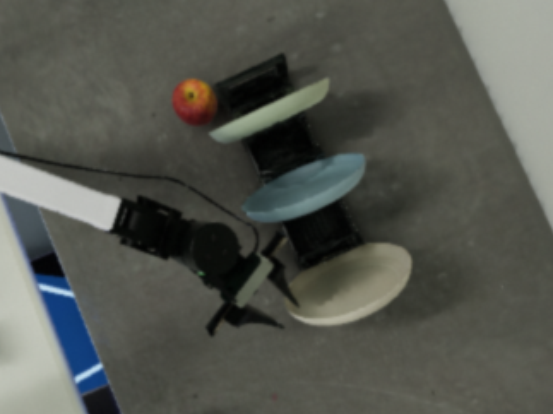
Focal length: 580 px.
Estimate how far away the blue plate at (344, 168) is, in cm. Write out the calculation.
Actual size ≈ 18.0 cm
Opposite edges: (245, 213), (364, 166)
Apparent size = √((364 - 245)² + (213 - 166)²) = 128 px
Distance from the camera = focal length × actual size / apparent size = 580 × 18.0 / 128 = 81.6 cm
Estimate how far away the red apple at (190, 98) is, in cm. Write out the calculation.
Actual size ≈ 7.6 cm
Opposite edges: (177, 85), (212, 120)
Apparent size = √((212 - 177)² + (120 - 85)²) = 49 px
Distance from the camera = focal length × actual size / apparent size = 580 × 7.6 / 49 = 90.0 cm
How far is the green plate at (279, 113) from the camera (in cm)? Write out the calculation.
Actual size ≈ 17.6 cm
Opposite edges: (216, 140), (328, 87)
Apparent size = √((328 - 216)² + (140 - 87)²) = 124 px
Distance from the camera = focal length × actual size / apparent size = 580 × 17.6 / 124 = 82.3 cm
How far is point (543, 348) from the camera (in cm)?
92.3
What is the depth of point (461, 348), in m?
0.932
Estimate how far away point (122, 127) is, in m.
0.986
